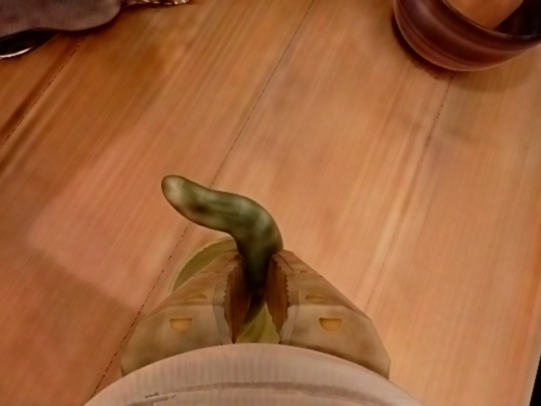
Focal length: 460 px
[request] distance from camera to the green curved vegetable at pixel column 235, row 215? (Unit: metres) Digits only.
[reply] 0.181
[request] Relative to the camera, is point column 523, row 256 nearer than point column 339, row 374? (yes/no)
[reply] no
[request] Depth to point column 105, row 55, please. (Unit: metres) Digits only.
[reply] 0.366
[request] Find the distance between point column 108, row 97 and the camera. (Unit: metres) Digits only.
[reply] 0.356
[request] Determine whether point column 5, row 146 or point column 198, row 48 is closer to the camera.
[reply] point column 5, row 146
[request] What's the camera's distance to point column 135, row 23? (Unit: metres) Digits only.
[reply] 0.380
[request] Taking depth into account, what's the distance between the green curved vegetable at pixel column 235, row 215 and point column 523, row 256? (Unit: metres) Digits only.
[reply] 0.309
